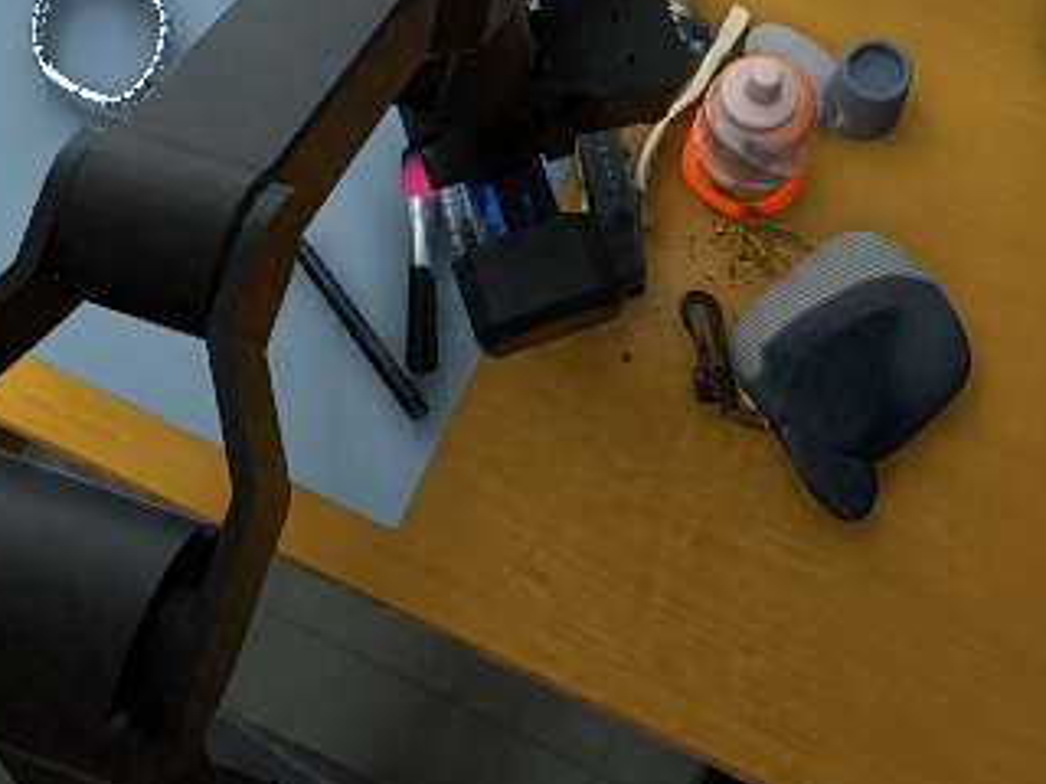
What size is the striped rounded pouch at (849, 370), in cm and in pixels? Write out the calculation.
Physical size ≈ 10.3 cm
Endpoints: (778, 442), (935, 284)
Size in the image = √((935 − 778)² + (442 − 284)²) = 223 px
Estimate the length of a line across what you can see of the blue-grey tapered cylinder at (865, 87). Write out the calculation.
Physical size ≈ 5.1 cm
Endpoints: (851, 139), (880, 39)
Size in the image = √((880 − 851)² + (139 − 39)²) = 104 px
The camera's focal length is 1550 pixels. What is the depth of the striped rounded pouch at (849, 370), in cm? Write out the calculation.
Distance from the camera = focal length × physical size / size in the image = 1550 × 10.3 / 223 = 71.6 cm
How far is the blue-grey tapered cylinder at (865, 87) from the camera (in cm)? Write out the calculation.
Distance from the camera = focal length × physical size / size in the image = 1550 × 5.1 / 104 = 76.0 cm
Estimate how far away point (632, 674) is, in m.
0.690
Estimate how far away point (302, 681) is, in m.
1.568
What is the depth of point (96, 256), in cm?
32.3
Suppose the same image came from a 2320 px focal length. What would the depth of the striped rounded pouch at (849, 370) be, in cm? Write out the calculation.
Distance from the camera = focal length × physical size / size in the image = 2320 × 10.3 / 223 = 107.2 cm
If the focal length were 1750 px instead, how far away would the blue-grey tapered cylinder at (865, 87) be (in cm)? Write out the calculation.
Distance from the camera = focal length × physical size / size in the image = 1750 × 5.1 / 104 = 85.8 cm
